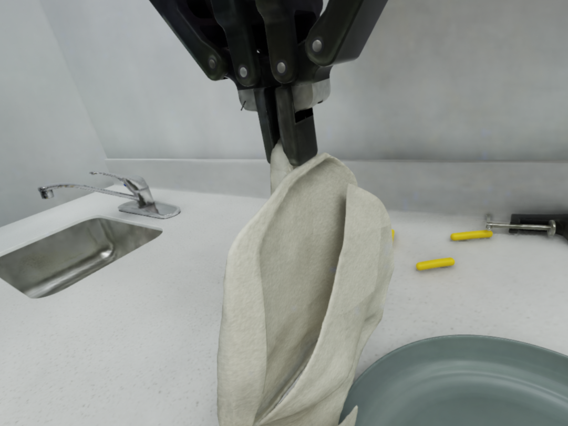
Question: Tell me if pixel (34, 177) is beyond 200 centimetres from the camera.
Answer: Nope

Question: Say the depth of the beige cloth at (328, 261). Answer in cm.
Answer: 20.5

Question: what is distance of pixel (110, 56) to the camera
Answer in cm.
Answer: 92.8

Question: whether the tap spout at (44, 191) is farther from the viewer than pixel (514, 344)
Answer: Yep

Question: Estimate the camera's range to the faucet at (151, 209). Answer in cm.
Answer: 82.2

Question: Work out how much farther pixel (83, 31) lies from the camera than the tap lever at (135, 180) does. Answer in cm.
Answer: 13.3

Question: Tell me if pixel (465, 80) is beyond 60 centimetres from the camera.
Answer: Nope

